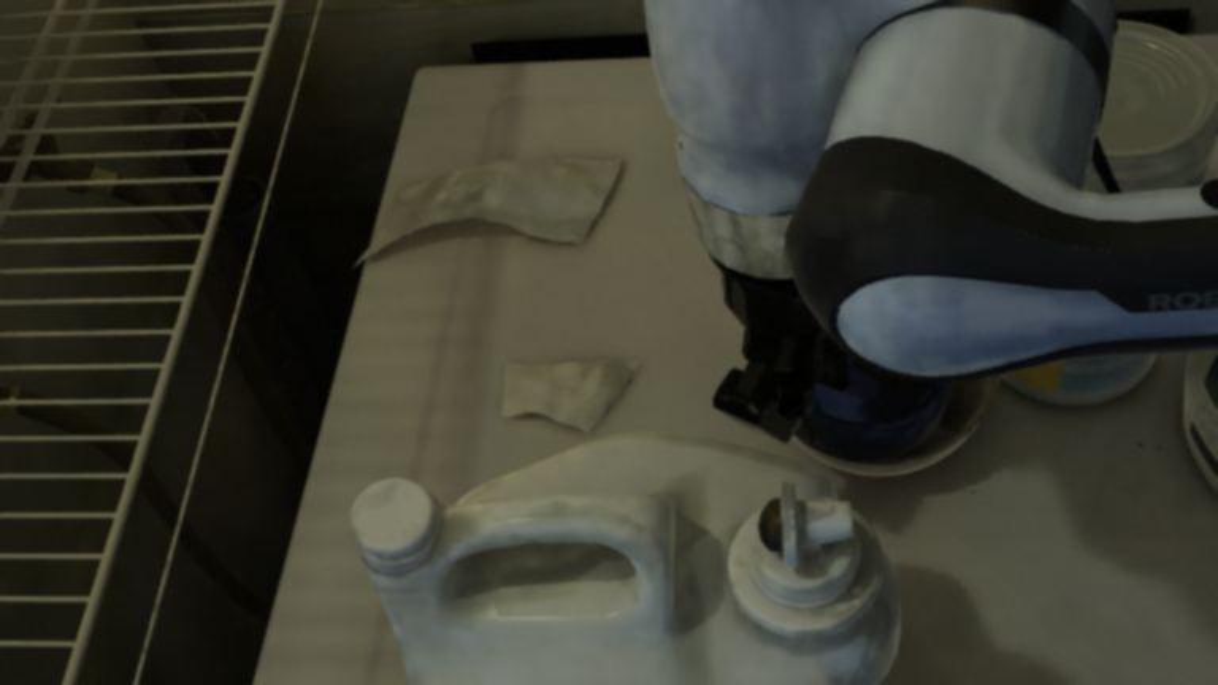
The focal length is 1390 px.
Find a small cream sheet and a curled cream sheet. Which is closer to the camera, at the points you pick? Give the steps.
Small cream sheet: at (568, 394), depth ≈ 90.5 cm
Curled cream sheet: at (541, 200), depth ≈ 100.1 cm
Depths: 90.5 < 100.1
Answer: small cream sheet
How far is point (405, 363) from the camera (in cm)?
95.2
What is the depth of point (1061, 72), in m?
0.490
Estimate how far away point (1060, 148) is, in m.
0.477
